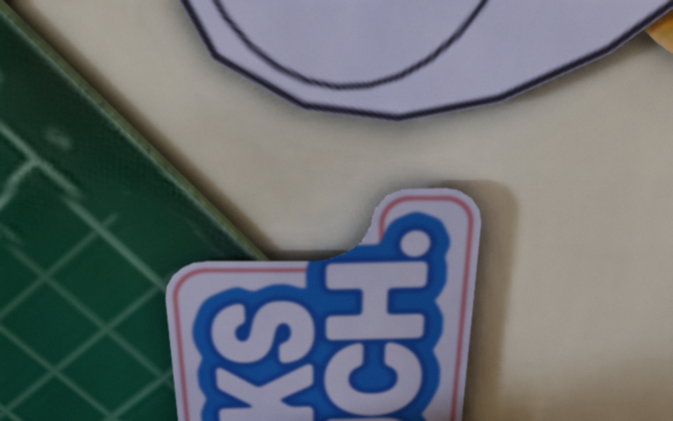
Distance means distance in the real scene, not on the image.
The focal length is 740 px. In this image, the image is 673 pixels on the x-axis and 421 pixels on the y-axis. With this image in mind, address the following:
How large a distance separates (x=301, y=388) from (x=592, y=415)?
42 mm

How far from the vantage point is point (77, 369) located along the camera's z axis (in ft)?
0.32

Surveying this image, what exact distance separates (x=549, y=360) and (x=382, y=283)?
0.091ft

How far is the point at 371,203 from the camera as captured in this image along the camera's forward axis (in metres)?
0.09

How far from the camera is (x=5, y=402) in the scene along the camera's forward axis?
0.10 metres

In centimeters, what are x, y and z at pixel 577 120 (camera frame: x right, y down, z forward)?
(2.8, -1.0, 8.6)

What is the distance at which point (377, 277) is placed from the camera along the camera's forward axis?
0.295ft

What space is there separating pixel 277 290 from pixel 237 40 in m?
0.03

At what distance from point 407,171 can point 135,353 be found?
0.139 feet

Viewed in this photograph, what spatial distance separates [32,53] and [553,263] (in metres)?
0.07

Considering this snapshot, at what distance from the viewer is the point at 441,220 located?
0.09 m

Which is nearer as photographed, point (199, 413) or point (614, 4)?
point (614, 4)

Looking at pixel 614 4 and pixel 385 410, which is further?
pixel 385 410

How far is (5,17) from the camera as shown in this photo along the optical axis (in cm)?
7.9

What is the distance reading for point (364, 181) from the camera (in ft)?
0.29

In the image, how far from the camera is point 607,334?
0.324 ft

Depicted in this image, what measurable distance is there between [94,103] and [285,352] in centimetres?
3.8

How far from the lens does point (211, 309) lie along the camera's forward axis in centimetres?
9.2

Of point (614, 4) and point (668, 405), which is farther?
point (668, 405)

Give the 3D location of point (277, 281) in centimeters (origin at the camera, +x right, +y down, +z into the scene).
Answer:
(-0.7, 0.9, 9.0)

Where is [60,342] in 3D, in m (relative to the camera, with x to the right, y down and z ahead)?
(-0.036, 0.017, 0.096)
